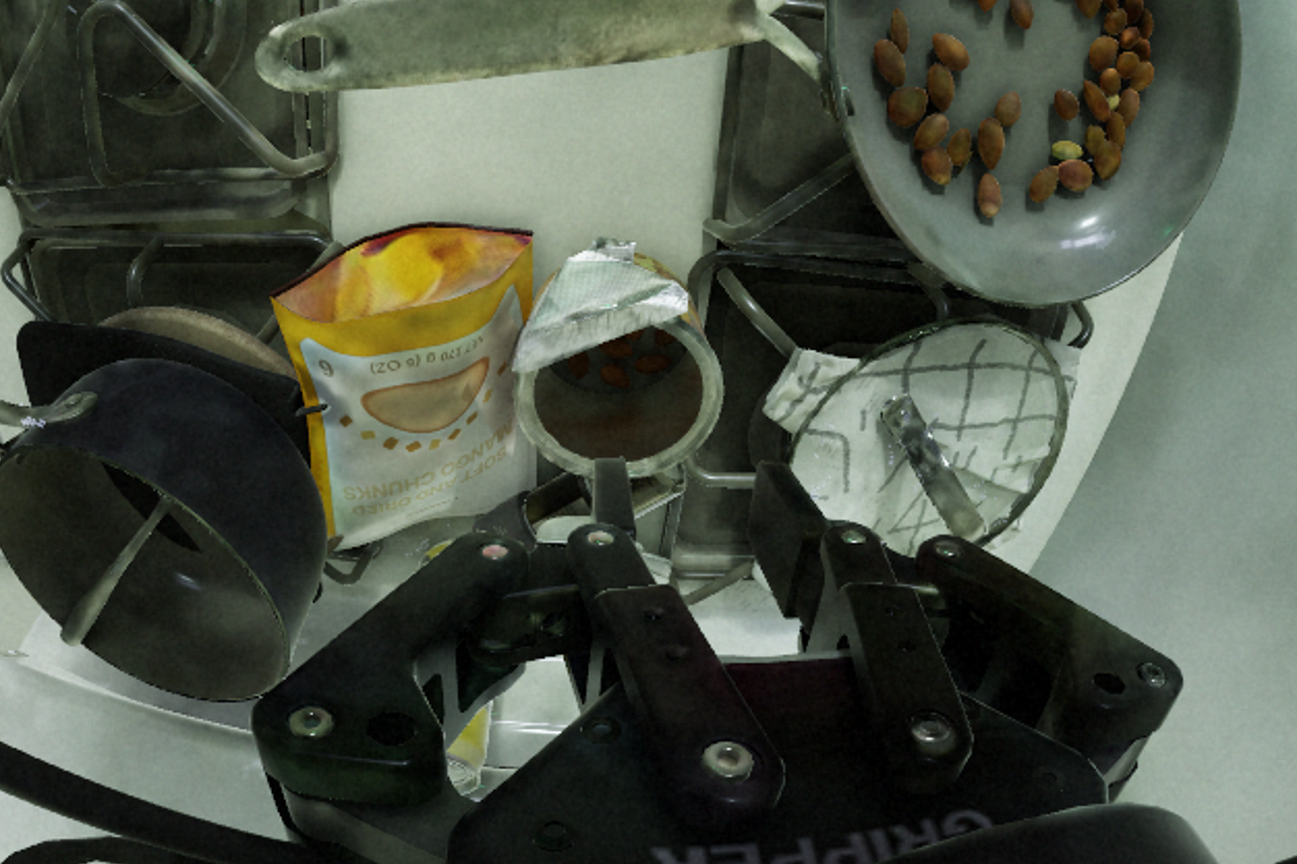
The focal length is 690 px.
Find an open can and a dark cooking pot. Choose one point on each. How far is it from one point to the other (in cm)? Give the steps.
Open can: pixel (581, 421), depth ≈ 32.6 cm
Dark cooking pot: pixel (262, 539), depth ≈ 24.9 cm
Gap in the image plane ≈ 13.5 cm
Depth gap = 32.6 - 24.9 = 7.7 cm
Total distance = √(gap in the image plane² + depth gap²) = √(13.5² + 7.7²) = 15.5 cm
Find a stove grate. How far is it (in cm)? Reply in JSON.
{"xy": [815, 247], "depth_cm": 29.8}
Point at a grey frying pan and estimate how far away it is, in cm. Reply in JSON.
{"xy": [1003, 59], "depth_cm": 21.8}
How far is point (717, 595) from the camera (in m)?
0.431
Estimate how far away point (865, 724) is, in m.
0.074
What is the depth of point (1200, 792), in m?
0.217
